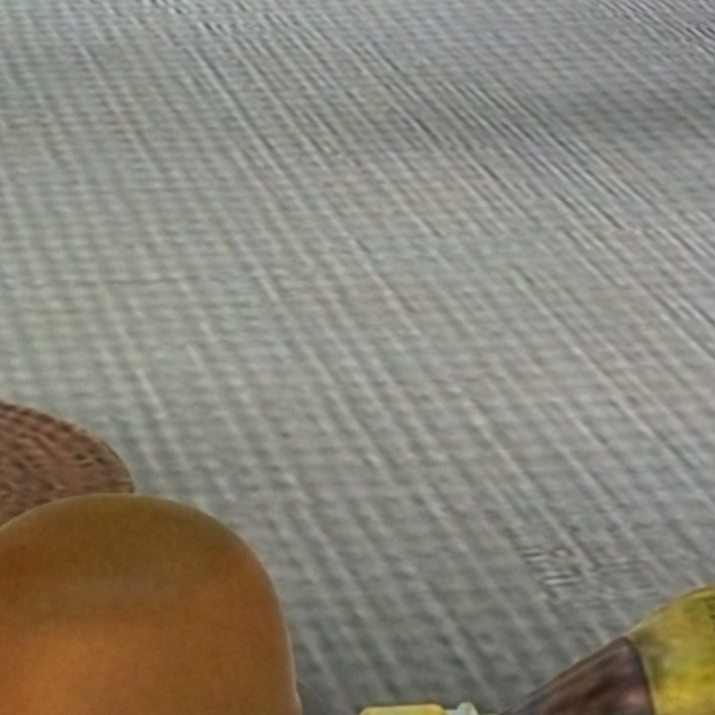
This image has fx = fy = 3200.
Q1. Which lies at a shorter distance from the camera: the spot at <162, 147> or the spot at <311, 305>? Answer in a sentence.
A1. That would be the spot at <311, 305>.

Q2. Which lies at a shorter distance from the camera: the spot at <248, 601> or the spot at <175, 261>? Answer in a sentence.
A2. That would be the spot at <248, 601>.

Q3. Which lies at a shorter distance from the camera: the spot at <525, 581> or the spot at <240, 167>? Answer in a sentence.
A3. That would be the spot at <525, 581>.

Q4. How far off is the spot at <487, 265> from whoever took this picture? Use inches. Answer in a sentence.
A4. It's about 38.4 inches away.

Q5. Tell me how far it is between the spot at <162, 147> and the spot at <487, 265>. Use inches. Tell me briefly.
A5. Around 6.4 inches.

